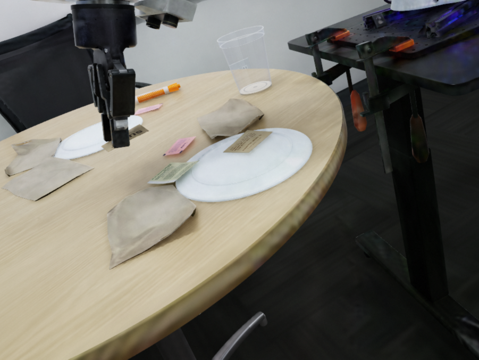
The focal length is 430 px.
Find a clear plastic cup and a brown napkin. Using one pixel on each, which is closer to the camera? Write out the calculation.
Clear plastic cup: at (241, 63), depth ≈ 80.2 cm
Brown napkin: at (161, 203), depth ≈ 53.8 cm
Depths: 53.8 < 80.2
Answer: brown napkin
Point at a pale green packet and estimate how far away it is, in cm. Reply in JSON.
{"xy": [169, 174], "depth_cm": 59.3}
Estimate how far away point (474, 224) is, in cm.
139.5
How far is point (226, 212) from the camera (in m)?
0.482
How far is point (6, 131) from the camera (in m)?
1.735
